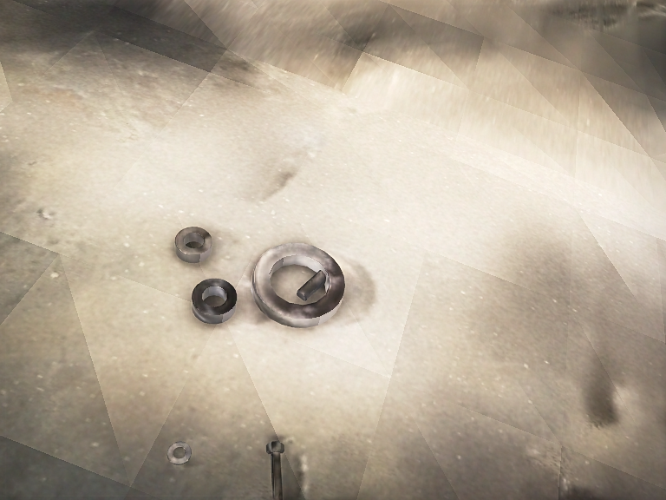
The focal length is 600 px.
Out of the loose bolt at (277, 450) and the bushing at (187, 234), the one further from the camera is the bushing.
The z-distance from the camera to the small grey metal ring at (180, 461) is 33.6 centimeters.
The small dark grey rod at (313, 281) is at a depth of 42.2 centimeters.
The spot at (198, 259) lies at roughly 42.0 centimeters from the camera.
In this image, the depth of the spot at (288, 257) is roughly 42.8 centimeters.
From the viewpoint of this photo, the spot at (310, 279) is 42.3 centimeters away.
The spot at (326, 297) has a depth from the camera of 40.9 centimeters.
